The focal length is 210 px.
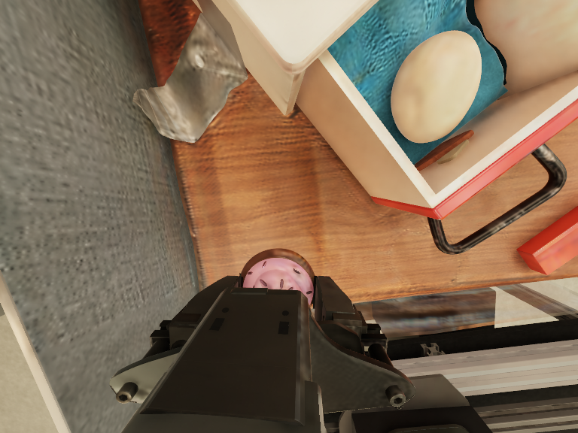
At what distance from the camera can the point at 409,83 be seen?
0.115 metres

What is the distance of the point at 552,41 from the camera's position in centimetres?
11.1

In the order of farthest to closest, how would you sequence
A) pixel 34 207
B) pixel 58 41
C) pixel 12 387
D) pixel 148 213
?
pixel 12 387
pixel 148 213
pixel 58 41
pixel 34 207

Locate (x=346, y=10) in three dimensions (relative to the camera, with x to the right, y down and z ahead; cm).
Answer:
(2.2, -8.0, 8.0)

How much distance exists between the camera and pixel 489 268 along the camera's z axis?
20.8 centimetres

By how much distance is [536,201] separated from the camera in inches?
6.02

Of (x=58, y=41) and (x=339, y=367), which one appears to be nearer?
(x=339, y=367)

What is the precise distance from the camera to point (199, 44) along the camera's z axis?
173 millimetres

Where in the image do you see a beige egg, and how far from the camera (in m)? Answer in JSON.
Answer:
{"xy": [436, 73], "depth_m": 0.107}

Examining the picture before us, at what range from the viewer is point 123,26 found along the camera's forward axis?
0.171 m

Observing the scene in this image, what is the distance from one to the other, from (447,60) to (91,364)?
0.238m

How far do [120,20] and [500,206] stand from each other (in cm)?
37.0

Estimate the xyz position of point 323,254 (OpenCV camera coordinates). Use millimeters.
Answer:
(35, 38, 207)

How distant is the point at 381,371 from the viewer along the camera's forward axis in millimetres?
68

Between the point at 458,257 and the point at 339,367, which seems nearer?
the point at 339,367

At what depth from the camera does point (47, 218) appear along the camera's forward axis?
0.319 feet

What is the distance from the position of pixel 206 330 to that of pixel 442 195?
12.3 centimetres

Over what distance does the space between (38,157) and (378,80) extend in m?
0.187

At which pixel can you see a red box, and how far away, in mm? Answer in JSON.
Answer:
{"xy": [558, 249], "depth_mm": 188}
